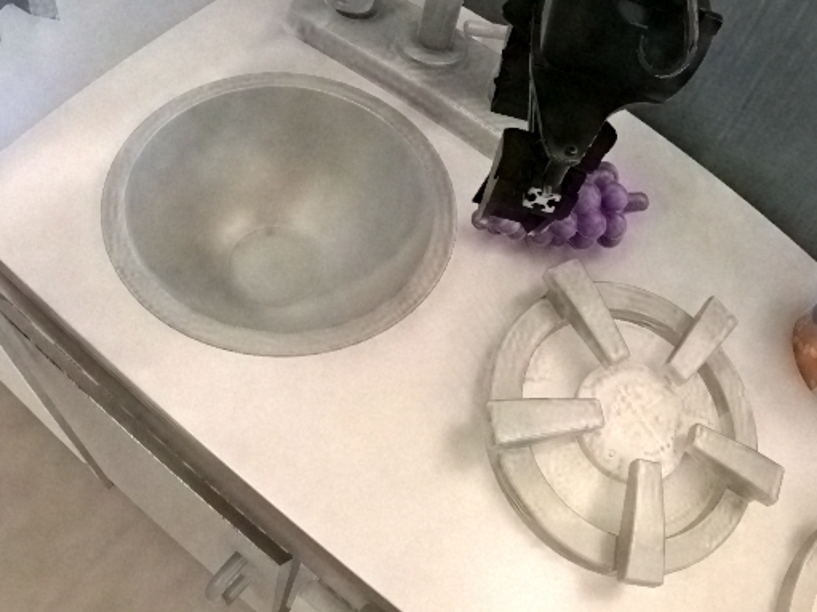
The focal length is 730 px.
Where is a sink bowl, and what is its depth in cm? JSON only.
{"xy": [328, 210], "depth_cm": 37.6}
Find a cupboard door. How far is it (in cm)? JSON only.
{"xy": [242, 553], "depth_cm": 38.0}
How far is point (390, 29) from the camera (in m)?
0.345
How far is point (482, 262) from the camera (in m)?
0.313
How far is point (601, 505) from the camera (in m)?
0.275
